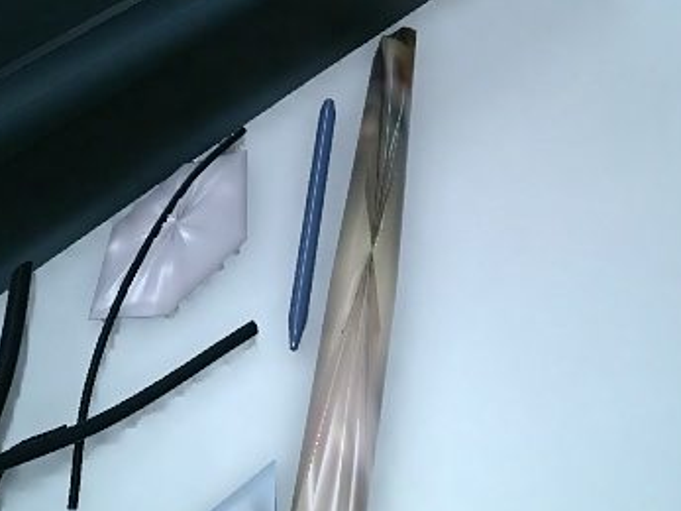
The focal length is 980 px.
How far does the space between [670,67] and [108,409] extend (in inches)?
8.89

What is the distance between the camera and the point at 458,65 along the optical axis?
328mm

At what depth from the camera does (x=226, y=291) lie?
26.9cm

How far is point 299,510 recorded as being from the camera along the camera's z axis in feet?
0.76

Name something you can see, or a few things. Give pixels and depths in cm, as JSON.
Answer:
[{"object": "flat pale hexagon", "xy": [189, 227], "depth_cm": 27.0}, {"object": "long brown strip", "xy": [330, 425], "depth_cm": 24.2}]

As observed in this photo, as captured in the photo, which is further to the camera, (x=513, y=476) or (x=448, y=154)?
(x=448, y=154)

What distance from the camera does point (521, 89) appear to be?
1.072 ft

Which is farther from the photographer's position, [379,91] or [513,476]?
[379,91]

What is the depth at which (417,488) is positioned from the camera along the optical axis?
247mm

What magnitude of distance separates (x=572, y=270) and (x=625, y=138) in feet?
0.19

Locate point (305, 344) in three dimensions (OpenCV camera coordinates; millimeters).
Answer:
(-10, 24, 264)

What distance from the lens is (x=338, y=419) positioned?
242 millimetres

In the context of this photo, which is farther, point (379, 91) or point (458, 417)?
point (379, 91)

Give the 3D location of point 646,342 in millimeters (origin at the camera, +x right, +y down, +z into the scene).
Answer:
(87, 25, 281)

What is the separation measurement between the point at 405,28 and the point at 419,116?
0.04 meters

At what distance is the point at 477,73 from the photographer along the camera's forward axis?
1.076 feet

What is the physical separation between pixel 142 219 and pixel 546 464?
0.416 feet

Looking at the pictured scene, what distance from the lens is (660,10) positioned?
1.175 feet
